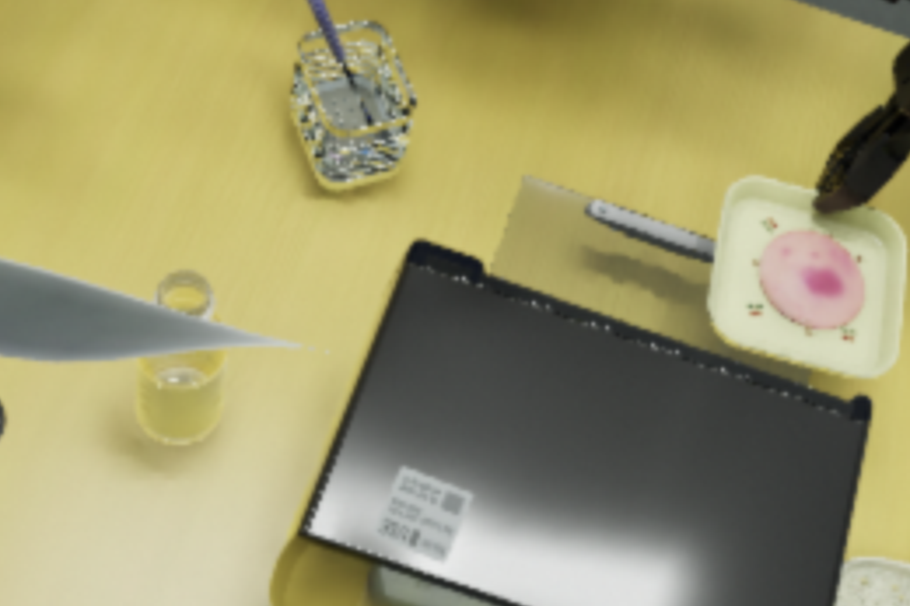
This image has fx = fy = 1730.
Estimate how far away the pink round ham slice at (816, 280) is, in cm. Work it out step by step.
True span ≈ 8.6 cm
Edges: (759, 280), (863, 280)
Apparent span = 863 - 759 = 104 px
Distance = focal length × true span / apparent span = 1730 × 8.6 / 104 = 143.1 cm
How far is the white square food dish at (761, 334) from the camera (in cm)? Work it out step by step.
True span ≈ 15.6 cm
Edges: (714, 252), (902, 303)
Apparent span = √((902 - 714)² + (303 - 252)²) = 195 px
Distance = focal length × true span / apparent span = 1730 × 15.6 / 195 = 138.4 cm
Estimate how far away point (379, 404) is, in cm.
114.4
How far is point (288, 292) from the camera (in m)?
1.396
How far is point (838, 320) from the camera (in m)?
1.347
